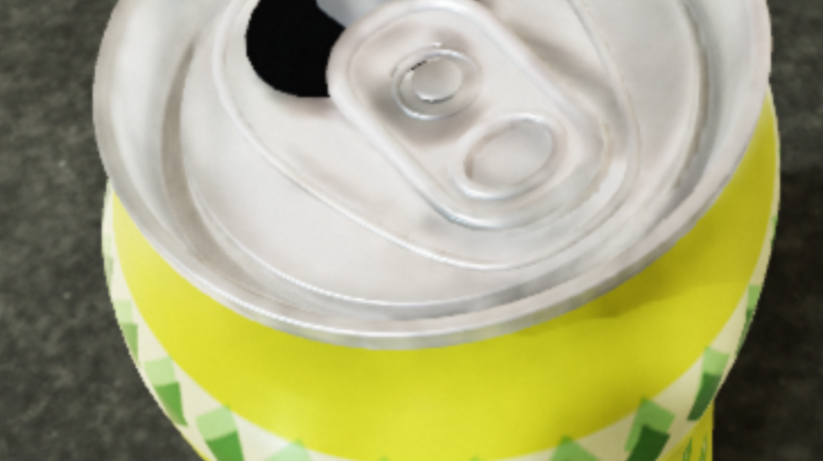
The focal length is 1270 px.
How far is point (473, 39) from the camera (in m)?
0.106
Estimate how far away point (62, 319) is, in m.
0.227
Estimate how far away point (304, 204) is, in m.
0.100
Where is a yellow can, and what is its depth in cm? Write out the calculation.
Pixel: (534, 59)
Edge pixels: (106, 272), (766, 272)
Size in the image = 766 - 106 = 660 px
Physical size ~ 5.5 cm
Depth = focal length * physical size / size in the image = 1270 * 5.5 / 660 = 10.6 cm
